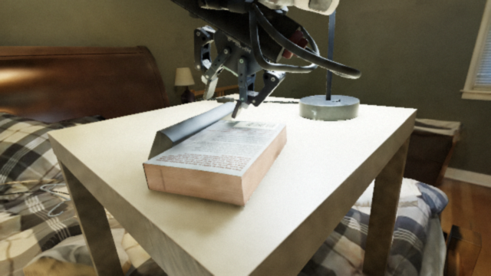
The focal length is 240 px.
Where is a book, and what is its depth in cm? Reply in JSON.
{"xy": [222, 168], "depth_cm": 21.4}
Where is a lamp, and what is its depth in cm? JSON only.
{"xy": [340, 103], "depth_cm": 46.4}
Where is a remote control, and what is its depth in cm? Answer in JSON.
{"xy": [175, 134], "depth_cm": 28.3}
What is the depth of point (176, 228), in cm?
18.8
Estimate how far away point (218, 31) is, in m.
0.316
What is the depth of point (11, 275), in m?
0.649
